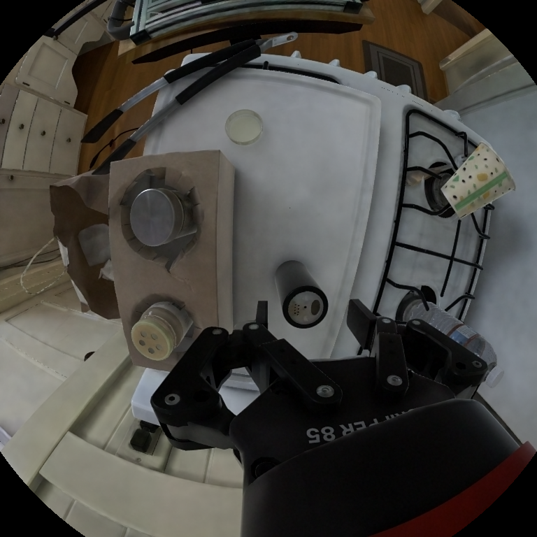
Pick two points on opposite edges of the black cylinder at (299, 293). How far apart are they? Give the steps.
True span ≈ 3.5 cm
Endpoints: (280, 303), (318, 284)
Span in the image = √((318 − 280)² + (303 − 284)²) = 42 px
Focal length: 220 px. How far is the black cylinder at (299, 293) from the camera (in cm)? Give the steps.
Depth = focal length × true span ÷ span in the image = 220 × 3.5 ÷ 42 = 18.3 cm
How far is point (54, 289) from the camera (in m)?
0.884
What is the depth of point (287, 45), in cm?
91.5
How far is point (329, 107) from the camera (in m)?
0.211
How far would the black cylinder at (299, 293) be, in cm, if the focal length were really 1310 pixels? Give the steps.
Depth = focal length × true span ÷ span in the image = 1310 × 3.5 ÷ 42 = 109.2 cm
